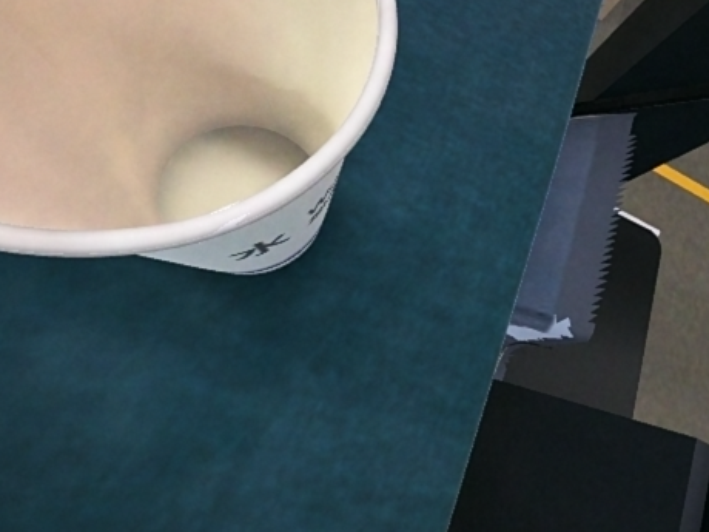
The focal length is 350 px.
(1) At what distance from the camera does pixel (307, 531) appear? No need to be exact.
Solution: 12 centimetres, roughly.
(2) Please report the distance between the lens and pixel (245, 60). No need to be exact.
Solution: It's about 10 centimetres away.
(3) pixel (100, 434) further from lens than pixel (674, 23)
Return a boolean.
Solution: false
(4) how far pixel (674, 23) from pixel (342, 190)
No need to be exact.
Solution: 41 centimetres or so.
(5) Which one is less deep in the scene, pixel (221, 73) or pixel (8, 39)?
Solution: Pixel (8, 39), by the look of it.
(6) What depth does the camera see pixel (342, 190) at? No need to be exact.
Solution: Looks like 14 centimetres.
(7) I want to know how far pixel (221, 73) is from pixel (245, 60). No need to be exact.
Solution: 1 centimetre
